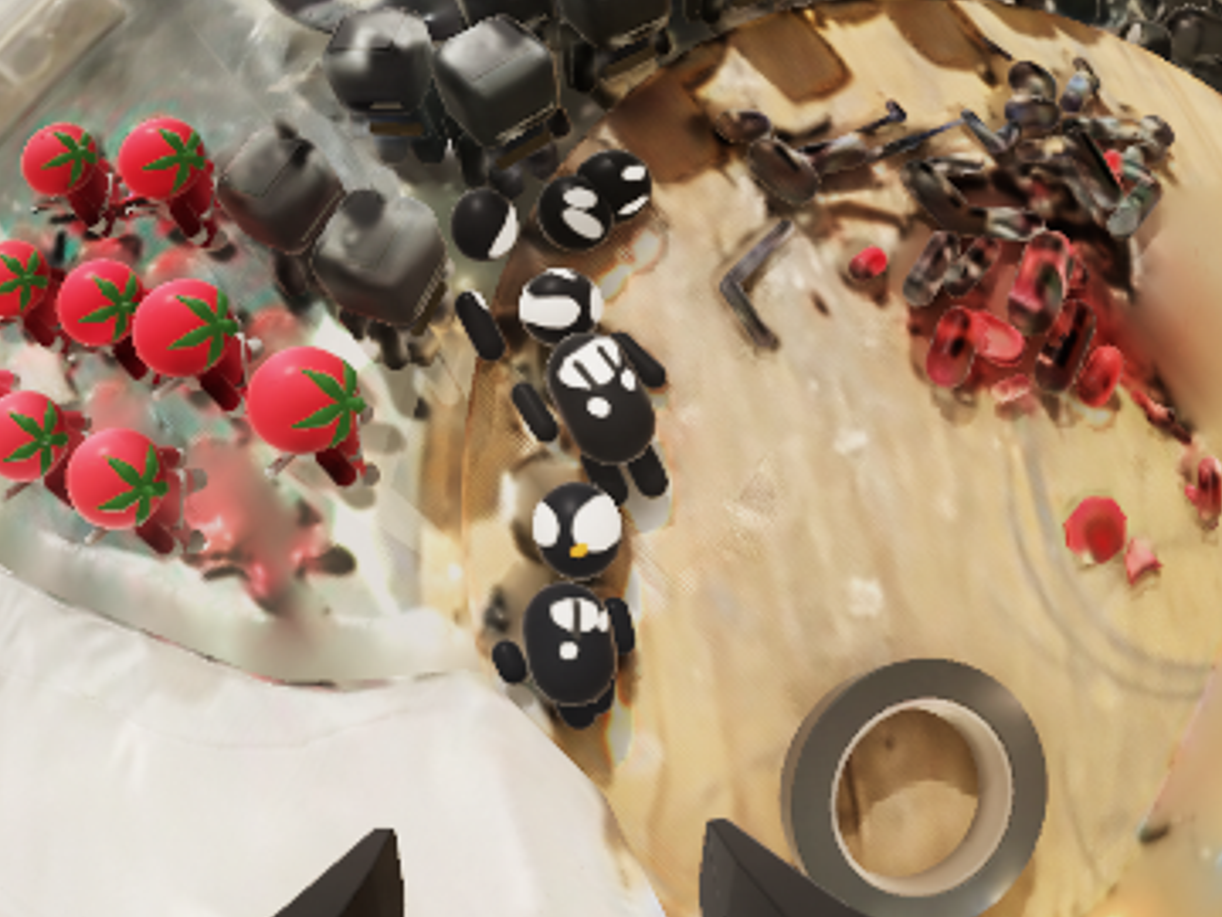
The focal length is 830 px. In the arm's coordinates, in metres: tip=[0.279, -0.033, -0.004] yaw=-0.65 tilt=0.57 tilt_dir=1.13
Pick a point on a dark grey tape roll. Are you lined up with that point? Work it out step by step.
Dark grey tape roll: at (816, 843)
Spot straight below the gripper: (583, 812)
Offset right in the image ≈ 0.049 m
Offset up in the image ≈ -0.009 m
Image right, in the arm's axes = (cos(yaw), sin(yaw)) = (cos(-0.65), sin(-0.65)) = (0.796, -0.605)
Image up, in the arm's axes = (-sin(yaw), cos(yaw)) = (0.605, 0.796)
Move = offset right · image right + offset up · image up = 0.049 · (0.796, -0.605) + (-0.009) · (0.605, 0.796) = (0.034, -0.037) m
Target = tip + move = (0.279, -0.033) + (0.034, -0.037) = (0.313, -0.070) m
Distance to move = √(0.034² + (-0.037)²) = 0.050 m
Lined up (within 0.02 m)? 0.050 ≥ 0.02, so no
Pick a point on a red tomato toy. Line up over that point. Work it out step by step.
Red tomato toy: at (310, 409)
Spot straight below the gripper: (583, 812)
Offset right in the image ≈ -0.057 m
Offset up in the image ≈ 0.088 m
Image right, in the arm's axes = (cos(yaw), sin(yaw)) = (cos(-0.65), sin(-0.65)) = (0.796, -0.605)
Image up, in the arm's axes = (-sin(yaw), cos(yaw)) = (0.605, 0.796)
Move = offset right · image right + offset up · image up = -0.057 · (0.796, -0.605) + 0.088 · (0.605, 0.796) = (0.008, 0.105) m
Target = tip + move = (0.279, -0.033) + (0.008, 0.105) = (0.287, 0.072) m
Distance to move = √(0.008² + 0.105²) = 0.105 m
Lined up before moving (within 0.02 m)? 0.105 ≥ 0.02, so no
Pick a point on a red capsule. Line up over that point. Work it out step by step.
Red capsule: at (1047, 266)
Spot straight below the gripper: (583, 812)
Offset right in the image ≈ 0.127 m
Offset up in the image ≈ 0.125 m
Image right, in the arm's axes = (cos(yaw), sin(yaw)) = (cos(-0.65), sin(-0.65)) = (0.796, -0.605)
Image up, in the arm's axes = (-sin(yaw), cos(yaw)) = (0.605, 0.796)
Move = offset right · image right + offset up · image up = 0.127 · (0.796, -0.605) + 0.125 · (0.605, 0.796) = (0.177, 0.023) m
Target = tip + move = (0.279, -0.033) + (0.177, 0.023) = (0.456, -0.010) m
Distance to move = √(0.177² + 0.023²) = 0.178 m
Lined up before moving (within 0.02 m)? 0.178 ≥ 0.02, so no
